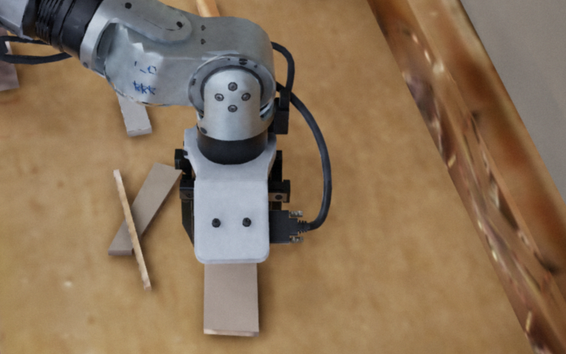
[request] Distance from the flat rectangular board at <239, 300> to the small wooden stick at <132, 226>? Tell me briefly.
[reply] Looks like 0.107 m.
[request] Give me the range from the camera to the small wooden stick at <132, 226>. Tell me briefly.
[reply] 0.832 m.
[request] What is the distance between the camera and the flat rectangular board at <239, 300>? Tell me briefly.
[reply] Estimated at 0.795 m.
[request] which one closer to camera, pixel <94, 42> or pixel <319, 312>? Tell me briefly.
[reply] Pixel <94, 42>, it seems.
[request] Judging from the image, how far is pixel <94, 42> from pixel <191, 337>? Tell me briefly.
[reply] Estimated: 0.251 m.
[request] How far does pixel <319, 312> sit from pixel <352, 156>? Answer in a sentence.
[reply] That's roughly 0.149 m.
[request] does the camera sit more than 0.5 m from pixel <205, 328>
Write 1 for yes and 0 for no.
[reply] 1
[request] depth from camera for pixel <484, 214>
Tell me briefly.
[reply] Maybe 0.837 m.
